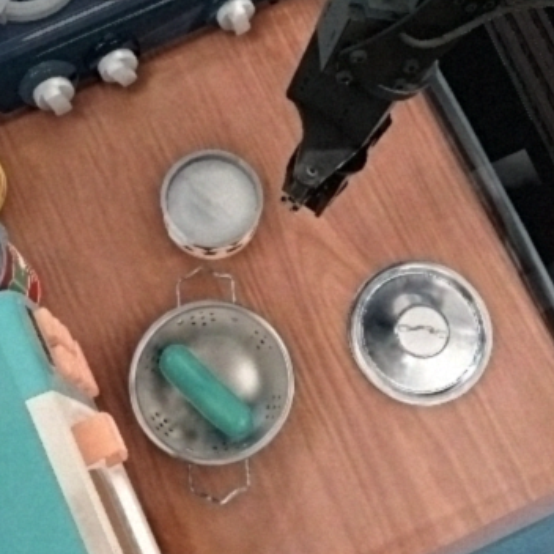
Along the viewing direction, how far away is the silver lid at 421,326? Roughly 462 millimeters
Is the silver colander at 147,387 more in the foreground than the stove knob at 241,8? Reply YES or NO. YES
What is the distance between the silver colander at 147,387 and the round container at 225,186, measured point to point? Roughly 142 millimeters
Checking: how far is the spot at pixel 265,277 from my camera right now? Roughly 476 millimeters
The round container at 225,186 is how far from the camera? Roughly 464 millimeters
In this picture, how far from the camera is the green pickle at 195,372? Roughly 423 millimeters
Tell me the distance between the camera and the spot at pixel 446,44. Roughly 273 millimeters
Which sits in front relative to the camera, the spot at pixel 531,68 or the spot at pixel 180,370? The spot at pixel 180,370
